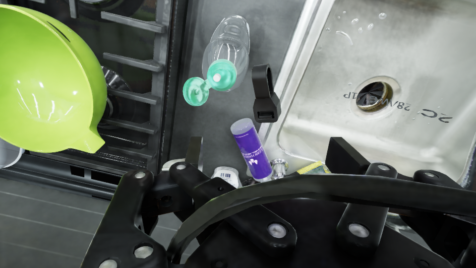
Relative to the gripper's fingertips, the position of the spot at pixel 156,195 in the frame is lower.
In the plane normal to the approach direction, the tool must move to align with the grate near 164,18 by 10.7 centimeters to the left and 8.4 centimeters up.
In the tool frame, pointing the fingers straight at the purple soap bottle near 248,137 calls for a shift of 2.7 centimeters to the right and 12.8 centimeters down.
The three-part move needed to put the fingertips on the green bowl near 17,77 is 34.0 centimeters to the left, 0.3 centimeters up and 22.5 centimeters forward.
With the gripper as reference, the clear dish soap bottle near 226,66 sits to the left.
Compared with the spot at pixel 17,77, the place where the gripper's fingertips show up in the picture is lower.
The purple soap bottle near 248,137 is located 31.2 centimeters from the end effector's fingertips.
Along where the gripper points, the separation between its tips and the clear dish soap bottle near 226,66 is 8.9 centimeters.
